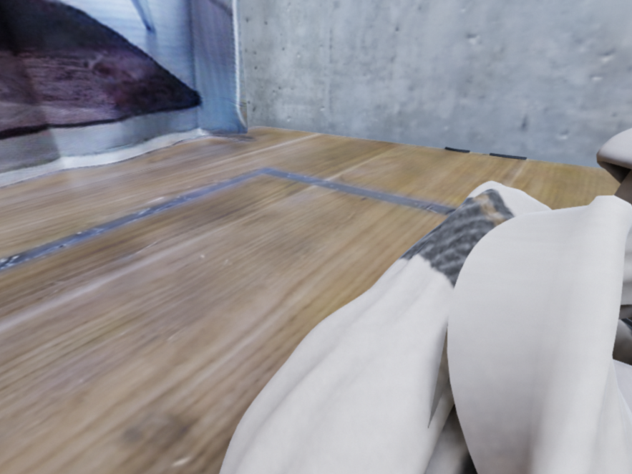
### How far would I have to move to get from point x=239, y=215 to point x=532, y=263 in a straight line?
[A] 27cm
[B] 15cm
A

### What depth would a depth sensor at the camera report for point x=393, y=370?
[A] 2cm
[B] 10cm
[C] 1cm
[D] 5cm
B

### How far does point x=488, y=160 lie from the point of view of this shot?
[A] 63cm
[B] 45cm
B

